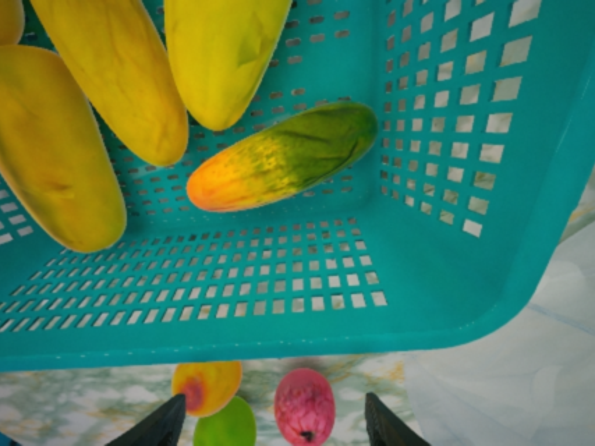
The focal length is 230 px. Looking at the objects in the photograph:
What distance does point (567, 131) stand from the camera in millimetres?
67

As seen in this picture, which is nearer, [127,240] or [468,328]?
[468,328]

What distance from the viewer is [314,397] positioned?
23.0 cm

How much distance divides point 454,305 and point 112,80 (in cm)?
19.7

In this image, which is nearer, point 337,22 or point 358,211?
point 337,22

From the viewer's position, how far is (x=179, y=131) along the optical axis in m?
0.133

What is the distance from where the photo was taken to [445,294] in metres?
0.111

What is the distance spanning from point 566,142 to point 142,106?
17.1cm

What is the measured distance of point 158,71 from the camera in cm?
11.9

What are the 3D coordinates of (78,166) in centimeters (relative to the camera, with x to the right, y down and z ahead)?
(-13.8, -3.5, 13.6)

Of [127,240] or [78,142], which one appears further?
[127,240]

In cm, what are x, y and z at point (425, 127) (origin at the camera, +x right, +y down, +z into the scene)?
(6.3, -4.7, 11.5)

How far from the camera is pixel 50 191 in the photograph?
132 millimetres

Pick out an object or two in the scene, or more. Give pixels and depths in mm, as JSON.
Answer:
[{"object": "round pinkish-red fruit", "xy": [314, 413], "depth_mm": 221}, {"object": "green orange papaya", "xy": [276, 155], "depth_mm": 120}, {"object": "elongated yellow-orange fruit", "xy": [45, 169], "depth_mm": 128}, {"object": "teal plastic basket", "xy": [466, 291], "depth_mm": 105}]

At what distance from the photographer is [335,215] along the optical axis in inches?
7.07

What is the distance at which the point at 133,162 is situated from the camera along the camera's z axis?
0.565 ft
